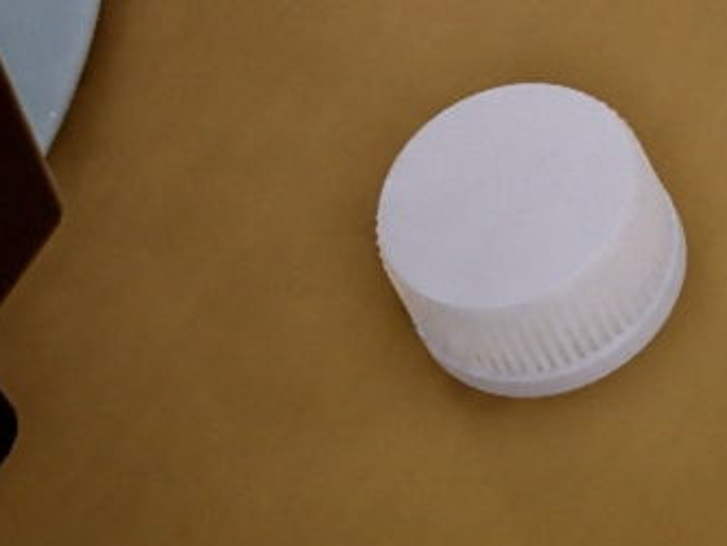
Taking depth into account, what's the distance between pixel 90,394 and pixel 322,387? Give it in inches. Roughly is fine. 1 inch.
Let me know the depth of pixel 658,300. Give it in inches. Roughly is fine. 18 inches.
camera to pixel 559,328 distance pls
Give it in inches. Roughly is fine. 17 inches.
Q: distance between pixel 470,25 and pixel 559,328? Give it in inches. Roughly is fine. 2 inches.
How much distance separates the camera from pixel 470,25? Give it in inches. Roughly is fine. 19 inches.
